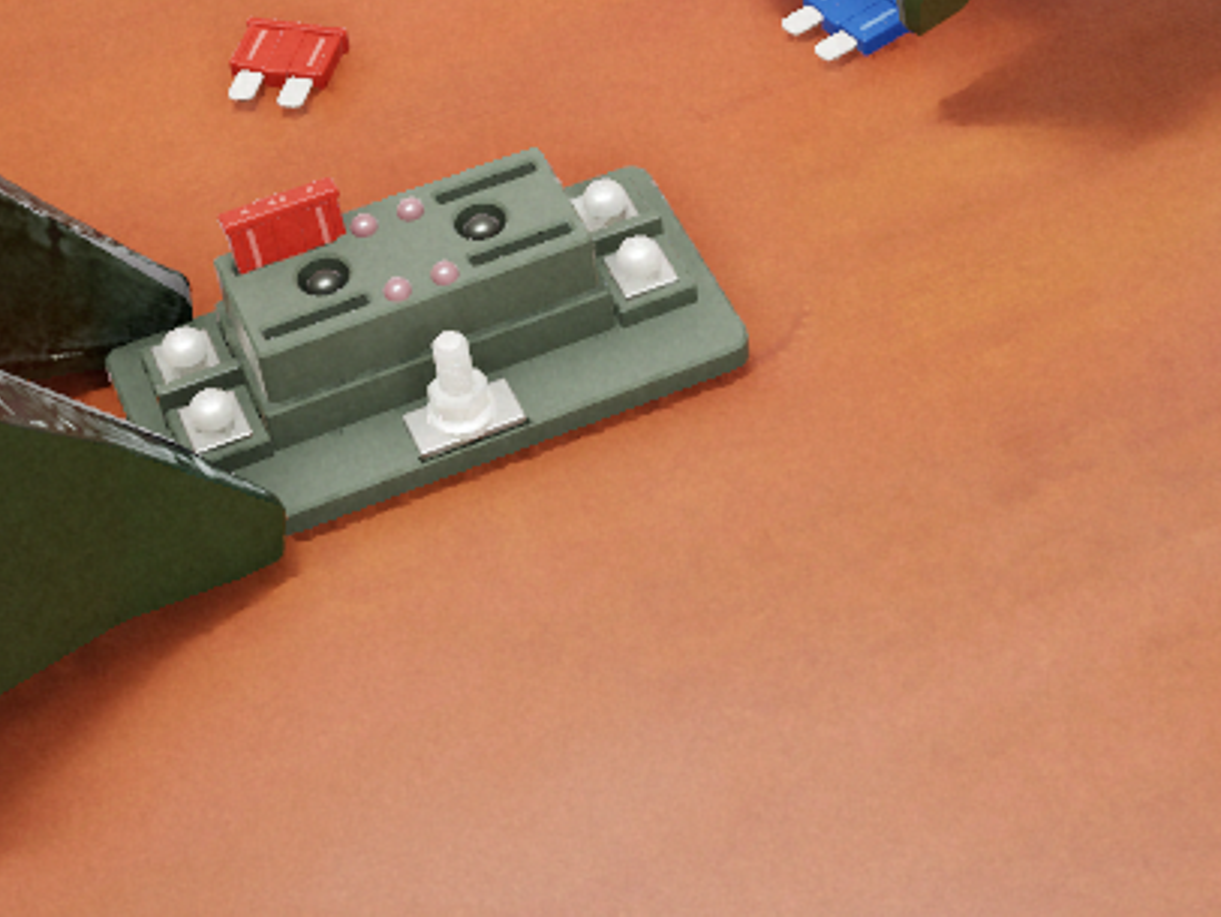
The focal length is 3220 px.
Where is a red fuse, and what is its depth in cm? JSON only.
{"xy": [296, 64], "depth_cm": 58.8}
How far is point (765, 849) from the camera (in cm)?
46.6
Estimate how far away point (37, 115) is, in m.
0.588
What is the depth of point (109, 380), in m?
0.540
